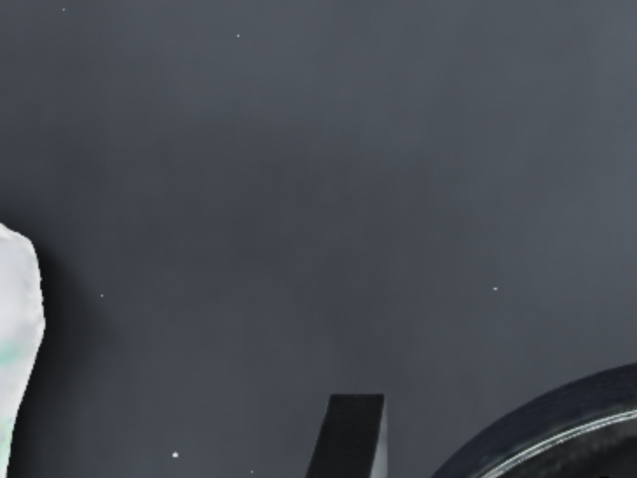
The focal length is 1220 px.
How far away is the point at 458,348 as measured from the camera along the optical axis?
9.40 inches

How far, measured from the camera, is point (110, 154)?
0.237 metres

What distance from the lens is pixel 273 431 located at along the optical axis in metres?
0.248

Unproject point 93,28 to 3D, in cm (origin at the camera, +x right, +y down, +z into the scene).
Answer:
(-4.1, -3.9, 23.1)

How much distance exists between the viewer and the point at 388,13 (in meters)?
0.223

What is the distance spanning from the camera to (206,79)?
231mm

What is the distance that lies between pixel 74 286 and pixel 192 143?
0.125 feet

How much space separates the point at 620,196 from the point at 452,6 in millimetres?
48

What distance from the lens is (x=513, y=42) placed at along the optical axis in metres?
0.222

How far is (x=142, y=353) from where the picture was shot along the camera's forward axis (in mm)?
247

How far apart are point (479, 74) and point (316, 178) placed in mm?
37

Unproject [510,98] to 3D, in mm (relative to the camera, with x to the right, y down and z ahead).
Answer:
(36, -26, 225)

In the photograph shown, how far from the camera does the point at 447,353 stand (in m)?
0.239

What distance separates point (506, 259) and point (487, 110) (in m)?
0.029

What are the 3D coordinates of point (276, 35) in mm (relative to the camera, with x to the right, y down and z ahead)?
(-8, -37, 227)

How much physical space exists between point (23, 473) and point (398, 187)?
99 millimetres

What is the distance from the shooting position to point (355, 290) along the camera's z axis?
0.781ft
